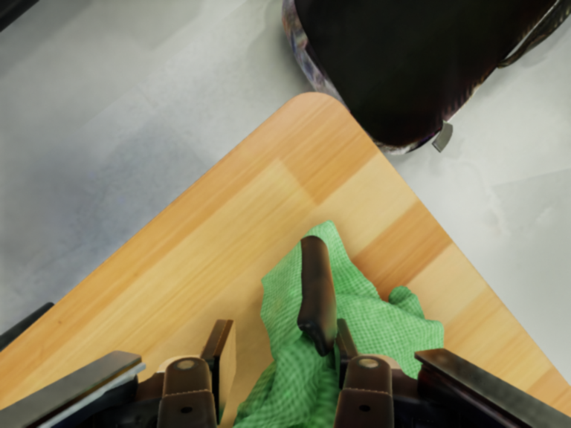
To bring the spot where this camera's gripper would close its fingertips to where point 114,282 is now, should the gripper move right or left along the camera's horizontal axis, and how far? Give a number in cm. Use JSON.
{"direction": "left", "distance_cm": 7.6}

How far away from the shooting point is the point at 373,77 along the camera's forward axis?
0.624 meters

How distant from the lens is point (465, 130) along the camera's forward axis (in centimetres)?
81.5

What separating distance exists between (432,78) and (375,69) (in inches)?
3.42

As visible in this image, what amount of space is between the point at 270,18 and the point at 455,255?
0.656 metres

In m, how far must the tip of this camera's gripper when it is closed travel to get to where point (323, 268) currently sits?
0.035

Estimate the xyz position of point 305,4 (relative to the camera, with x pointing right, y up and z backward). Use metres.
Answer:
(0.028, 0.299, -0.604)

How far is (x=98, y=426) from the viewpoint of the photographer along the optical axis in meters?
0.107

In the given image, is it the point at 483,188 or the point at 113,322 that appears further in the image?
the point at 483,188

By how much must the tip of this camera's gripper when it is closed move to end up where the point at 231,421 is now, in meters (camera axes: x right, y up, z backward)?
(-0.025, -0.052, -0.041)

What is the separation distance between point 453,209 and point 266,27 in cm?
49.0

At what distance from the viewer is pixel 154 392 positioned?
4.48 inches

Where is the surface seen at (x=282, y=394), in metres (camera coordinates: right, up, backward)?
(-0.001, -0.051, -0.119)

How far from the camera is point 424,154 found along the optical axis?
80.7 cm

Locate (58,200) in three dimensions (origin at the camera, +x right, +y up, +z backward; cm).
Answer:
(-38.9, 2.4, -72.3)

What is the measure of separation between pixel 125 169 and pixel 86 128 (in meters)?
0.092

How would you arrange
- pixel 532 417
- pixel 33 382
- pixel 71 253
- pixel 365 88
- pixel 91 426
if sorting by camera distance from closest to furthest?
pixel 532 417
pixel 91 426
pixel 33 382
pixel 365 88
pixel 71 253

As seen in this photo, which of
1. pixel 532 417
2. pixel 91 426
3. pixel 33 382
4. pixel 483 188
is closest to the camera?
pixel 532 417

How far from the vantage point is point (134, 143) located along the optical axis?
2.404 feet

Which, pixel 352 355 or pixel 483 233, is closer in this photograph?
pixel 352 355

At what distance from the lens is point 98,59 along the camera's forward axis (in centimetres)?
71.3

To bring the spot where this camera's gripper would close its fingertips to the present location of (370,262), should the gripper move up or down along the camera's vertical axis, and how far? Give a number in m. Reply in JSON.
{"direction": "up", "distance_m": 0.025}

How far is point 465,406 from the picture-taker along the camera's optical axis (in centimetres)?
9.9

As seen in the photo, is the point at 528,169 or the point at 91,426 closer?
the point at 91,426

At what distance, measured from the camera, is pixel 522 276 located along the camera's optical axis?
858 millimetres

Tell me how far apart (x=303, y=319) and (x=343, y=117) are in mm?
110

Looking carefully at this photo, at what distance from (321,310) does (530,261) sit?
0.876 meters
